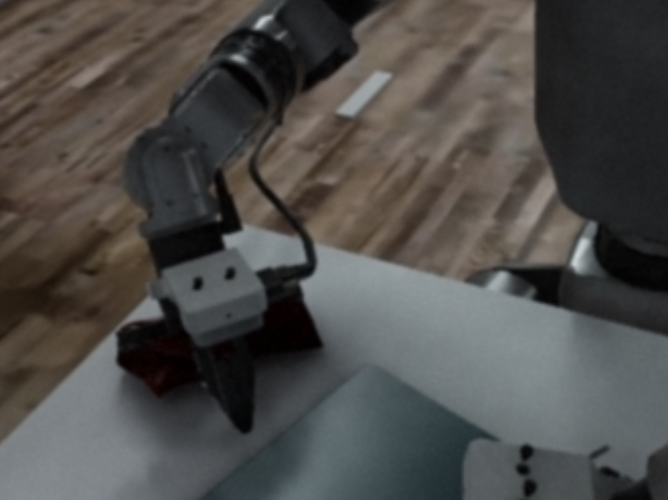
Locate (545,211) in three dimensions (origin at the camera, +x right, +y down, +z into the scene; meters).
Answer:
(0.476, -0.086, 2.111)

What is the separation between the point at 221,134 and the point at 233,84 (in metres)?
0.036

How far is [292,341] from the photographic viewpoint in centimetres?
66.8

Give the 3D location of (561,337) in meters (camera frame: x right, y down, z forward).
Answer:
(0.167, 0.065, 0.685)

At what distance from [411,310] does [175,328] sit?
0.210 m

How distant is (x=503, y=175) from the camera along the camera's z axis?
88.09 inches

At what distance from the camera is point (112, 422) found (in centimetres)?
62.9

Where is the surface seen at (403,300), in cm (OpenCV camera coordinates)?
(5.4, 4.0, 72.5)

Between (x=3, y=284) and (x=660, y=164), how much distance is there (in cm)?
164.7

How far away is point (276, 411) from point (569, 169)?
277 mm

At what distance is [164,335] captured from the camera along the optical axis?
0.588m

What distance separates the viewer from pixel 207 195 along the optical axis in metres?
0.568

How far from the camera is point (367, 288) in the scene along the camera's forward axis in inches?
29.08

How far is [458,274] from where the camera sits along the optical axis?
6.371 ft

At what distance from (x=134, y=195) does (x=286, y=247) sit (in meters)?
0.237

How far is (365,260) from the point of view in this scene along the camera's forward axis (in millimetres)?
769

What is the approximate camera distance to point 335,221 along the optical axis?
2.111m

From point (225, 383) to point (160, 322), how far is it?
0.060m
